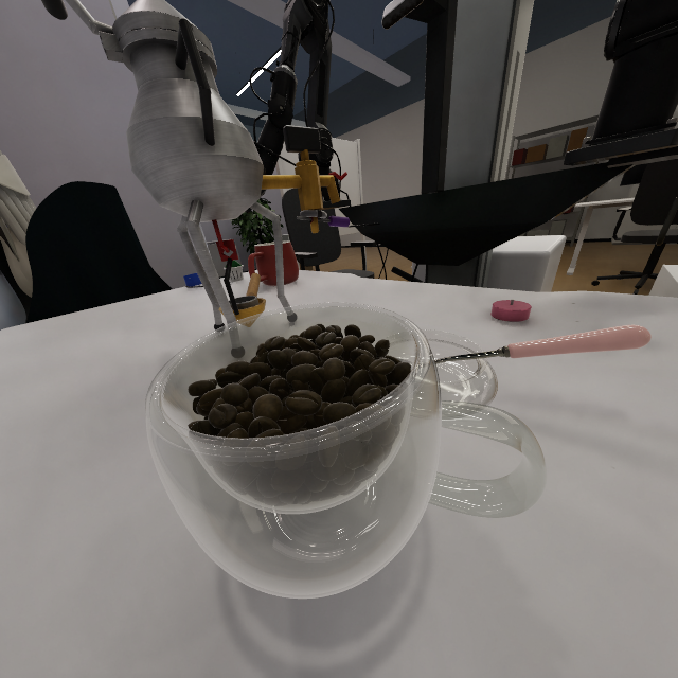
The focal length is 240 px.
How far away from the viewer does the bean at (270, 406) sit?
Roughly 65 mm
i need the depth for the clear coffee cup at (369, 485)
Roughly 50 mm
From the camera's point of view, is the silver metal pot at (174, 85) or point (296, 613) farther away?
The silver metal pot at (174, 85)
Is the candle at (516, 309) at less than 500 mm from the camera?
Yes
distance camera the pink spoon at (572, 344)
Roughly 133 mm
How much distance separates the camera from point (11, 447)?
Roughly 169 mm
